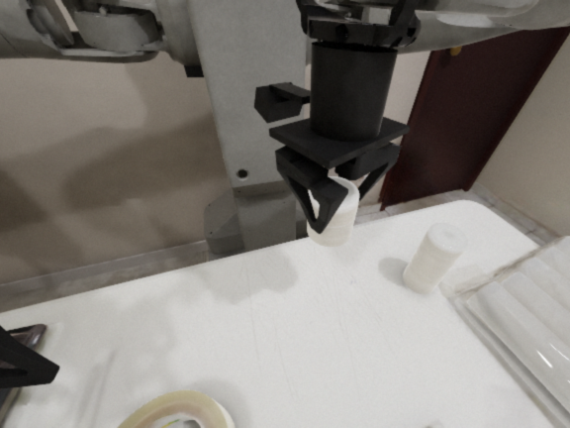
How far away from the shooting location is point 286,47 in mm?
405

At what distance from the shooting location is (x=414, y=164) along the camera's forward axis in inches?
55.23

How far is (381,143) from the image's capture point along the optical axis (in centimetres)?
16.4

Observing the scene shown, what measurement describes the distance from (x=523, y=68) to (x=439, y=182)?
2.664ft

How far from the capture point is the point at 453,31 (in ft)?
1.158

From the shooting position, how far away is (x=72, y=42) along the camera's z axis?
458 millimetres

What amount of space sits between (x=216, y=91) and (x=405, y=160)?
1.304m

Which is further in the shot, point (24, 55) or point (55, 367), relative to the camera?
point (24, 55)

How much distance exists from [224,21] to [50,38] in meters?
0.269

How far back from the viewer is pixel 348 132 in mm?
152

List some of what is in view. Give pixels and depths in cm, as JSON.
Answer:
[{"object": "white cup", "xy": [334, 240], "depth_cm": 23.5}]

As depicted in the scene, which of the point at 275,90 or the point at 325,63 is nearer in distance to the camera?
the point at 325,63

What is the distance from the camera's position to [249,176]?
563 millimetres

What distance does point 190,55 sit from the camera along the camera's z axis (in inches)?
17.90

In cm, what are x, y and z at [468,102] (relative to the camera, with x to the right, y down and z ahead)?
(110.8, -67.3, 117.6)

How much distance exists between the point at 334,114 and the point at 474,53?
1469 millimetres

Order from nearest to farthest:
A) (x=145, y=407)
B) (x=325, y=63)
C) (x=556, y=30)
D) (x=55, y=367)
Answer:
(x=325, y=63), (x=55, y=367), (x=145, y=407), (x=556, y=30)

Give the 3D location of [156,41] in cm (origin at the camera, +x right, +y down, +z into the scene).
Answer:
(-22.8, -32.1, 46.6)
